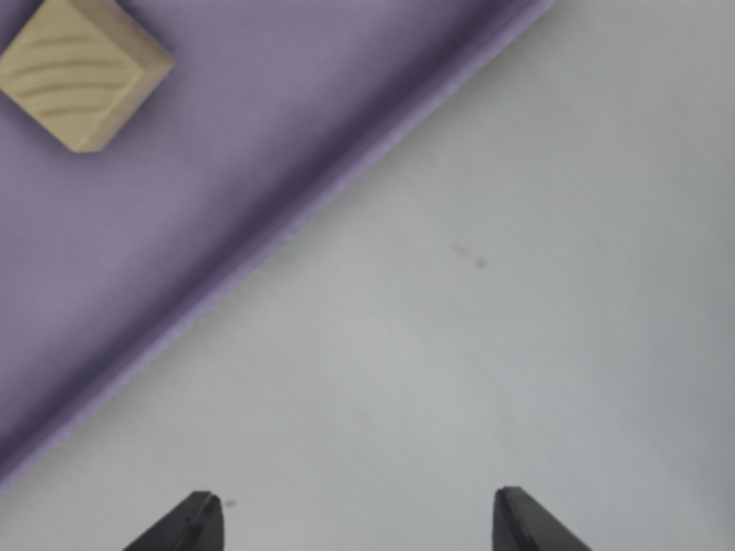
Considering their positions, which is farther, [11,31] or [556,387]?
[556,387]

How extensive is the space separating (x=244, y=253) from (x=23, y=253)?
5.2 centimetres

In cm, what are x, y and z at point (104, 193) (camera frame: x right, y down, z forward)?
(-5.7, -1.8, 21.9)

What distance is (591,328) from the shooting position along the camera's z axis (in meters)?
0.229

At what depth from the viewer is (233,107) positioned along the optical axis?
0.696 ft

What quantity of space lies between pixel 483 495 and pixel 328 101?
101 mm

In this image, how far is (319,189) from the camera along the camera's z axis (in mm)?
205

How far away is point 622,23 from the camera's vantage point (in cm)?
20.7

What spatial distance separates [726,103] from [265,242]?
99 millimetres

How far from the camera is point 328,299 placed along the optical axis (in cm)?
22.9

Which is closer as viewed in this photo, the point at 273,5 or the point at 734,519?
the point at 273,5

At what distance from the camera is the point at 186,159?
216mm

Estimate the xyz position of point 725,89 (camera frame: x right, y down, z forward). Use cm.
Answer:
(7.3, -3.8, 21.0)

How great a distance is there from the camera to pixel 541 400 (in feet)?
0.772

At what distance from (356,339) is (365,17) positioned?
0.235ft

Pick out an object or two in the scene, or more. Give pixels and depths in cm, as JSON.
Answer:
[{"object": "white square chocolate", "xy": [69, 43], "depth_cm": 19.3}]

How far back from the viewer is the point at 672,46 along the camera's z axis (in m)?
0.208
